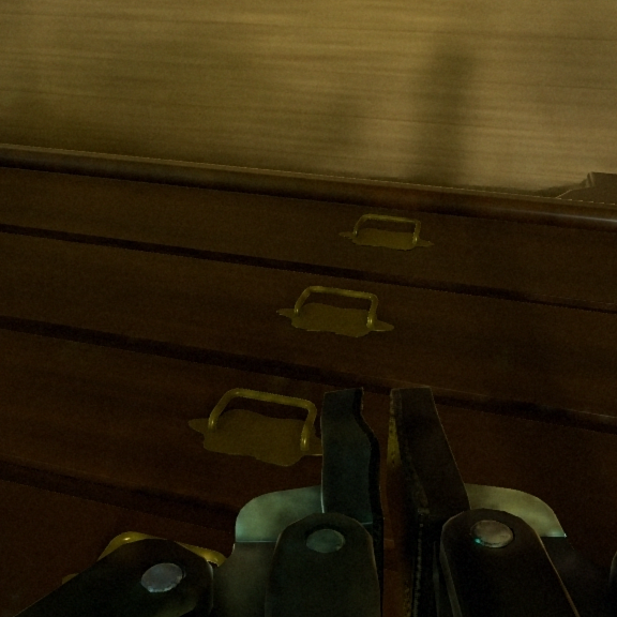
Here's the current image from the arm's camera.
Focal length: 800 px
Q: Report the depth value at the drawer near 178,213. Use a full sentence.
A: The distance between the lens and the drawer near 178,213 is 0.799 m.
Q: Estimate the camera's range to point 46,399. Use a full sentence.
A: The estimated depth of point 46,399 from the camera is 0.492 m.
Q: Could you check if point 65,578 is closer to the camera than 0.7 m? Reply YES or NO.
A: YES.
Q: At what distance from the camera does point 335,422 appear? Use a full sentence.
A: Relative to the camera, point 335,422 sits at a depth of 0.124 m.
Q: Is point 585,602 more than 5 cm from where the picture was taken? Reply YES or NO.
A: YES.
